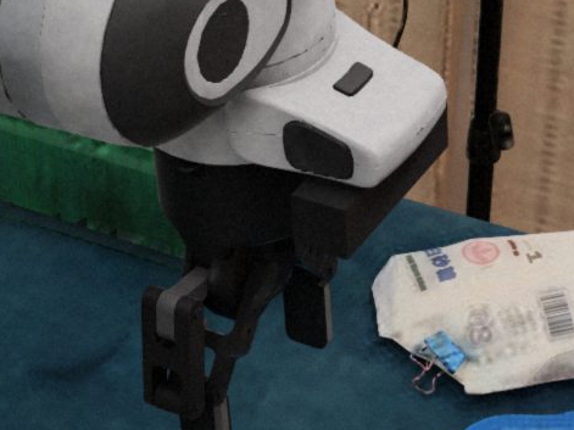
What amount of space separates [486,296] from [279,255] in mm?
542

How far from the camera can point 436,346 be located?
5.245 feet

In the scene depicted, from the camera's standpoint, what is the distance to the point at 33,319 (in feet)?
5.419

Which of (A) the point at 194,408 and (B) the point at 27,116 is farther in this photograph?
(A) the point at 194,408

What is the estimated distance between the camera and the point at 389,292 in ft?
5.443

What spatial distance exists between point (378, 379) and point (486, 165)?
43.6 cm

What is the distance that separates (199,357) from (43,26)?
0.215 meters

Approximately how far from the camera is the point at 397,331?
1628 millimetres

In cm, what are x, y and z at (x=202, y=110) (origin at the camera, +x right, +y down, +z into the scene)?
(-3.1, -3.9, 90.8)

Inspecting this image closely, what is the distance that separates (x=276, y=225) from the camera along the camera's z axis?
104.0 cm

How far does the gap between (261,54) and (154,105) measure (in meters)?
0.059

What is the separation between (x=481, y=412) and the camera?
1579 mm

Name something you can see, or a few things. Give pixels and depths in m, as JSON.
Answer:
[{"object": "stand", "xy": [481, 132], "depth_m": 1.980}, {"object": "white bag", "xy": [497, 316], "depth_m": 1.606}, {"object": "blue binder clip", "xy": [442, 342], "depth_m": 1.600}]

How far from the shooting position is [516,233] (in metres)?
1.727

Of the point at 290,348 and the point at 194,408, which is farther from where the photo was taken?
the point at 290,348

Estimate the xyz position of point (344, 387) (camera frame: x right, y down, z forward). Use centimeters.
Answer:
(3.7, 11.3, 159.8)

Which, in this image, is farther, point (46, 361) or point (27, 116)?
point (46, 361)

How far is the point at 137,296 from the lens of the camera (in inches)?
65.80
